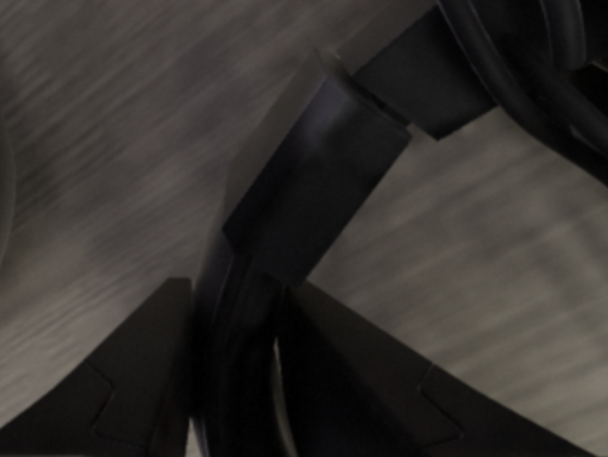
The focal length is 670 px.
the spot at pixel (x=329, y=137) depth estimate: 0.079 m
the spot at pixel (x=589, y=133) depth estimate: 0.075 m
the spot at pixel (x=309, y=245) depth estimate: 0.084 m
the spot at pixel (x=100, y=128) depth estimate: 0.154 m
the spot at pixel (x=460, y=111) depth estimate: 0.080 m
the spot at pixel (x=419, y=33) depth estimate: 0.079 m
